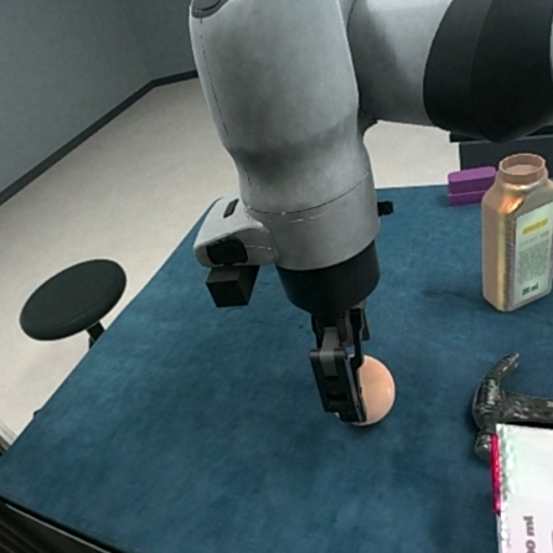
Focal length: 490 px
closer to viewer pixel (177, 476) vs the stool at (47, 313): Pixel (177, 476)
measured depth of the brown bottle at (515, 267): 49.2 cm
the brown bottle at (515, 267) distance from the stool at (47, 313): 120.4 cm
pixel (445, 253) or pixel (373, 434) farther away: Pixel (445, 253)
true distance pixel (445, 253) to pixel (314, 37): 43.8 cm
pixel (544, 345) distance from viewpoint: 48.8 cm
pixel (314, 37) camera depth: 24.6 cm
